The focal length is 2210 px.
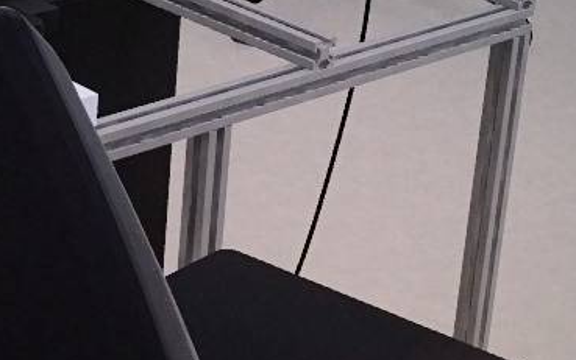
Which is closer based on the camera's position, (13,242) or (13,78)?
(13,242)

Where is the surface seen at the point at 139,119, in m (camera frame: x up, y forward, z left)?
(0.036, 1.312, 0.088)

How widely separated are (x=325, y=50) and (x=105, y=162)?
15.30 inches

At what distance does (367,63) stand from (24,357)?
57.0 cm

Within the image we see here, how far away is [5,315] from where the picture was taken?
0.93 meters

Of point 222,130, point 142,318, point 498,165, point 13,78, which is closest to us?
point 142,318

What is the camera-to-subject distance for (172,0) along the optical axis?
149.3cm

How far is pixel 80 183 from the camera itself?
997mm

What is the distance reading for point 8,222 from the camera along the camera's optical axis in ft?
3.17

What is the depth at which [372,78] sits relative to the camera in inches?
57.36

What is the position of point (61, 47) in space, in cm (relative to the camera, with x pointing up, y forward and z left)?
(10.2, 169.2, 17.4)

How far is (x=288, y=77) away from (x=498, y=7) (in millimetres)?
227

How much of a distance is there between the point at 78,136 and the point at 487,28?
22.32 inches

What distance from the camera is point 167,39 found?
5.828ft

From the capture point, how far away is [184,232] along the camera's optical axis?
1.39 metres

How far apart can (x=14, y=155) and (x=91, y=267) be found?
0.07 meters

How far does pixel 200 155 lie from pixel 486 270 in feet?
1.14

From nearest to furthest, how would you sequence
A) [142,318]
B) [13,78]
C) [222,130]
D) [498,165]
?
[142,318] < [13,78] < [222,130] < [498,165]

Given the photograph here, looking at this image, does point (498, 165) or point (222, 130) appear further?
point (498, 165)

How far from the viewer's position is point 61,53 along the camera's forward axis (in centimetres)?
169.4

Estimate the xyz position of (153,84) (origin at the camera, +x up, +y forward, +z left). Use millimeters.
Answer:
(77, 1782, 108)

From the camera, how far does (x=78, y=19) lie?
169.5 cm
